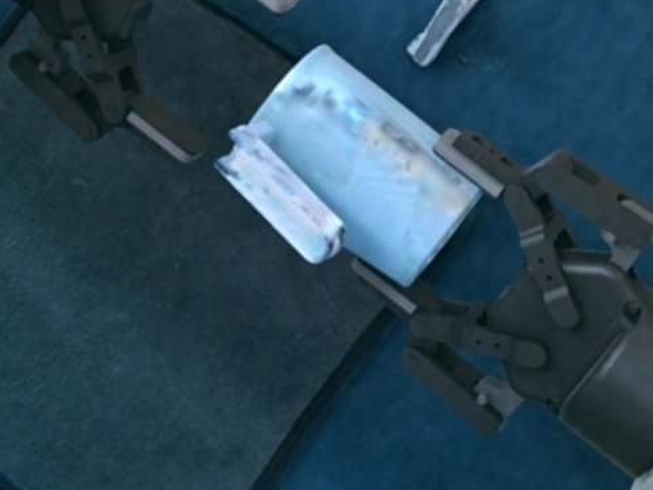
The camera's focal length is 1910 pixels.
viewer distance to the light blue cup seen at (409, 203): 87.0 centimetres
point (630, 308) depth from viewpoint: 87.0 centimetres
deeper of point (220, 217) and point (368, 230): point (220, 217)
